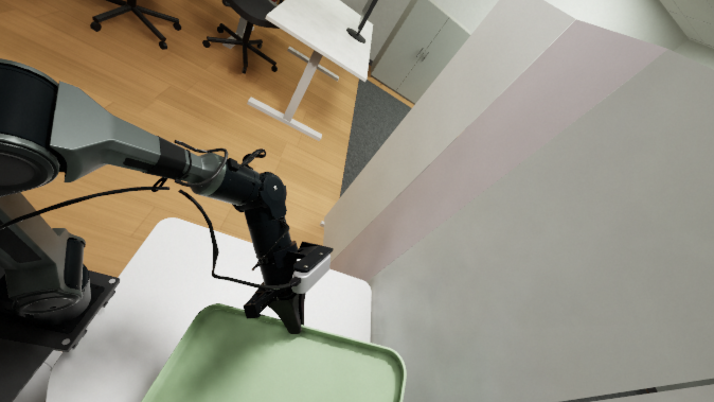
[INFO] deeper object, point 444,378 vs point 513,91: point 513,91
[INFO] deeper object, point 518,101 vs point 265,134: point 265,134
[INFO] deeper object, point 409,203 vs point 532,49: point 409,203
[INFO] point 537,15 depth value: 0.816m
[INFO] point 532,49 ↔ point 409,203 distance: 0.617m
